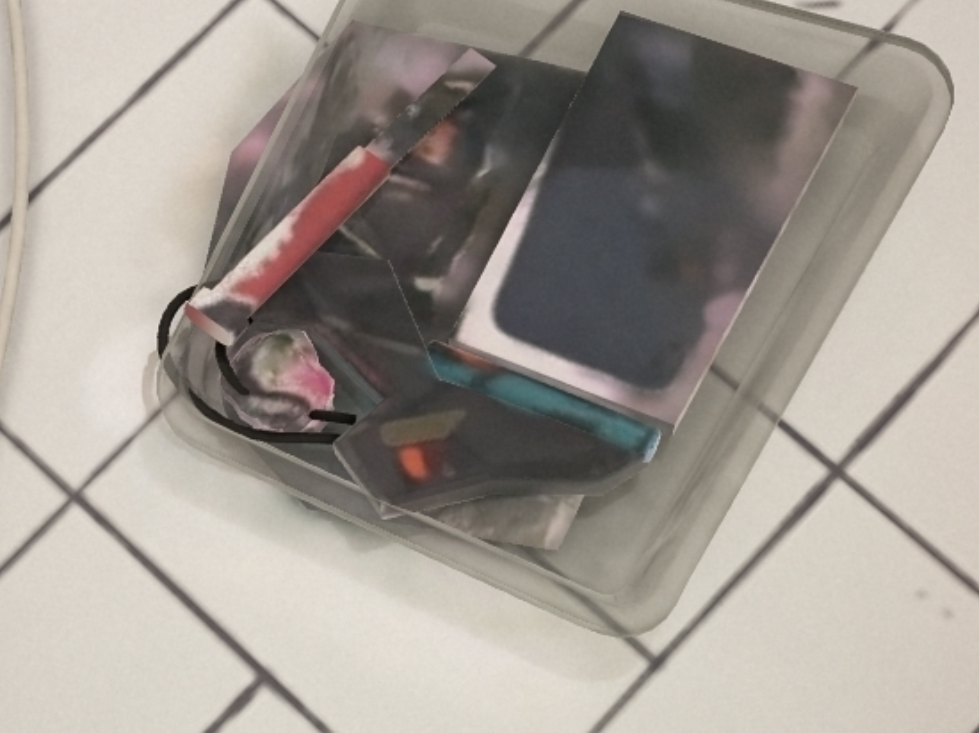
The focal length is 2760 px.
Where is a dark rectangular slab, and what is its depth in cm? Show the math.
Location: (607, 207)
Endpoints: (543, 158), (761, 272)
Size in the image = √((761 − 543)² + (272 − 158)²) = 246 px
Real size ≈ 9.2 cm
Distance = focal length × real size ÷ size in the image = 2760 × 9.2 ÷ 246 = 103.2 cm
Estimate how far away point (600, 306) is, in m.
1.020
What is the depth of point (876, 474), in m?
1.026
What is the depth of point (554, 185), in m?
1.038
